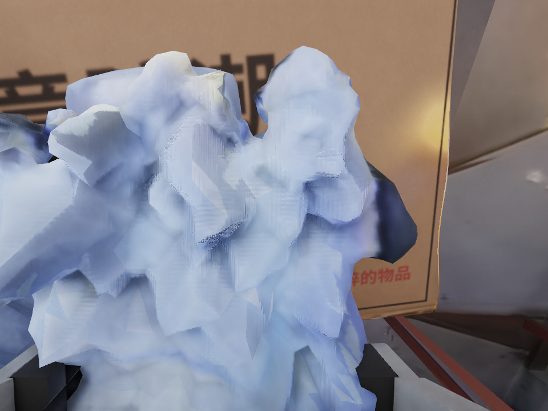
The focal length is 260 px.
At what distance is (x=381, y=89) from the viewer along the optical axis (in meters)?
0.30

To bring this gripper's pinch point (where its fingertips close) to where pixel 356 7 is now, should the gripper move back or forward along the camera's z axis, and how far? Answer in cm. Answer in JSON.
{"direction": "forward", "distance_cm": 18.9}

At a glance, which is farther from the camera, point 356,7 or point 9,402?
point 356,7

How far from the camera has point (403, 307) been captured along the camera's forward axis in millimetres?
377

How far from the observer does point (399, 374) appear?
7.1 cm

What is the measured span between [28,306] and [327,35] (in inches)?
14.10

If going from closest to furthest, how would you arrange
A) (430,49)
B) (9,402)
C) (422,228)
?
1. (9,402)
2. (430,49)
3. (422,228)

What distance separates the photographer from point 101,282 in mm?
64

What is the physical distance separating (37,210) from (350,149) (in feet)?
0.29

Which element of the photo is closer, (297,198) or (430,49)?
(297,198)

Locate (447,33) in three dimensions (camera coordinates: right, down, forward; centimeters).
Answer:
(17.5, -17.7, 29.6)

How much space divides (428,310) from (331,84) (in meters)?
0.40

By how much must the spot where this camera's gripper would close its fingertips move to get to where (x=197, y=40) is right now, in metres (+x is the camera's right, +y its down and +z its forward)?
(-0.056, -0.212, 0.165)

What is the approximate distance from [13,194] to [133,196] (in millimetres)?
30

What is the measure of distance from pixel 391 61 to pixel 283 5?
125mm

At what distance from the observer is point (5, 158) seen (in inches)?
2.41

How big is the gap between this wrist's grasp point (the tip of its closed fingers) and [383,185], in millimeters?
78

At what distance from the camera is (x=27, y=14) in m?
0.21

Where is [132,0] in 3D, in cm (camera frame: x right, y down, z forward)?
(-13.3, -19.1, 22.8)

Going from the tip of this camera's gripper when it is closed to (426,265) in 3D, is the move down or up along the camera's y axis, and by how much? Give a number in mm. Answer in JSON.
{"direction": "down", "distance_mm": 26}

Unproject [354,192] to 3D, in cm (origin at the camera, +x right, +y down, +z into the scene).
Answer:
(2.0, -0.3, 7.1)

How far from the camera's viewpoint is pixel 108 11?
0.23m

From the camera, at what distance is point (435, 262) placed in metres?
0.37

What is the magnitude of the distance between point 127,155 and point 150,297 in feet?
0.15

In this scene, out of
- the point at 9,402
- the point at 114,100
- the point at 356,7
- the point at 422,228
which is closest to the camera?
the point at 9,402

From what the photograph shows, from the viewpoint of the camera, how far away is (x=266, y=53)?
0.26m
